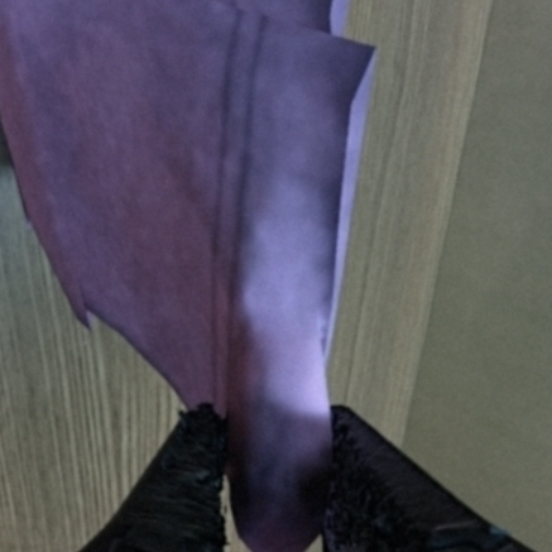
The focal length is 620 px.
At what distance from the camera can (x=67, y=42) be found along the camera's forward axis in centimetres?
9.7

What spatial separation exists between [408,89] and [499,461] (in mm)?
447

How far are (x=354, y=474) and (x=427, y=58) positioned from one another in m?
0.495

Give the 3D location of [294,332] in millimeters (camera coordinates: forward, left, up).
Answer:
(78, -2, -7)

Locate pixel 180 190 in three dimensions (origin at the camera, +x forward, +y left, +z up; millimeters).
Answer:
(90, 14, 13)

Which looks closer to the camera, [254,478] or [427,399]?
[254,478]

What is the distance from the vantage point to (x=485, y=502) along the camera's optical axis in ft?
2.491

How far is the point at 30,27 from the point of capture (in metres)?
0.101

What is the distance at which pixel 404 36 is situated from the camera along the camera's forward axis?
1.541 ft

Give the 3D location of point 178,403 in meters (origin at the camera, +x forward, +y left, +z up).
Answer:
(0.403, 0.064, -0.083)

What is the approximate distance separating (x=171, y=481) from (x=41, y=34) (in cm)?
7.8

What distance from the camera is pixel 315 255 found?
79 mm

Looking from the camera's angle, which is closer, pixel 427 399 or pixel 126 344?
pixel 126 344

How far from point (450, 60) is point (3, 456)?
1.526 ft

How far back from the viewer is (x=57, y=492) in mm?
341

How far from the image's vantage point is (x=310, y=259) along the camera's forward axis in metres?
0.079

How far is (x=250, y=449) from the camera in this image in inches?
3.00

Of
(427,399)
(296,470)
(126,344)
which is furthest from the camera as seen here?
(427,399)

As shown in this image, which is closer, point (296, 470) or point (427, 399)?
point (296, 470)

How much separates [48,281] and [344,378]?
0.366m

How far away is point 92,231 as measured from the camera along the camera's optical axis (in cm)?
12.6

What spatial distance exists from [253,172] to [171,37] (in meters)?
0.022

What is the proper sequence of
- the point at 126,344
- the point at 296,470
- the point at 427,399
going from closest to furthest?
1. the point at 296,470
2. the point at 126,344
3. the point at 427,399
